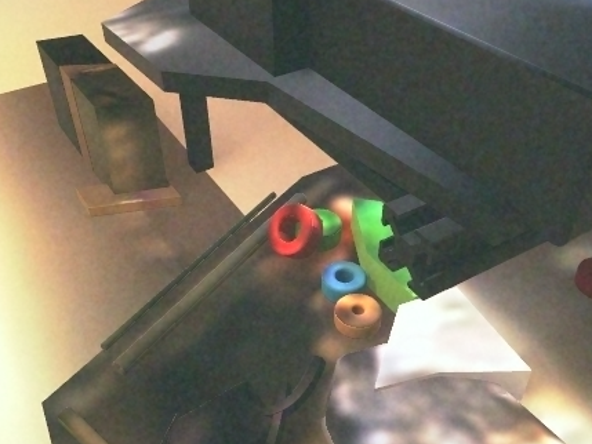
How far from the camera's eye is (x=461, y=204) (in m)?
0.155

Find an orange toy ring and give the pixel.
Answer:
[360, 323]

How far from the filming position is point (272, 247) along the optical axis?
0.416 meters

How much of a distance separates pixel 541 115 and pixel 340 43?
0.075 metres

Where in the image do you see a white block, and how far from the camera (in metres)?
[445, 334], 0.340 metres

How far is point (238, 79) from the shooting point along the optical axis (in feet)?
0.678

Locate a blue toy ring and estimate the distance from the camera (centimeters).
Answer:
(348, 281), 40.2 centimeters

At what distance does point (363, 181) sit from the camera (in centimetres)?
20.5

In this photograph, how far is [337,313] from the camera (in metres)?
0.369

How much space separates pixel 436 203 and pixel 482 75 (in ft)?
0.112

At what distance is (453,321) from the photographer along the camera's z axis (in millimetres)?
346

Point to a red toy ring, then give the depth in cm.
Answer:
(276, 235), 41.7 cm

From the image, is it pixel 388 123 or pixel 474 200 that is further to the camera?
pixel 388 123

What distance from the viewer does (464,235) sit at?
158mm

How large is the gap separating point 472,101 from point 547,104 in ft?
0.070

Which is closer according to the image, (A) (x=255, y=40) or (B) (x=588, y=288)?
(A) (x=255, y=40)

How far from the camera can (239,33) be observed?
219mm

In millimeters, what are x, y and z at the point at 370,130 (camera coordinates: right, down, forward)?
(21, -26, 179)

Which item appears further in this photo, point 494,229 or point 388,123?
point 388,123

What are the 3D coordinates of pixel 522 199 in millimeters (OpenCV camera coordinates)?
(52, -5, 148)
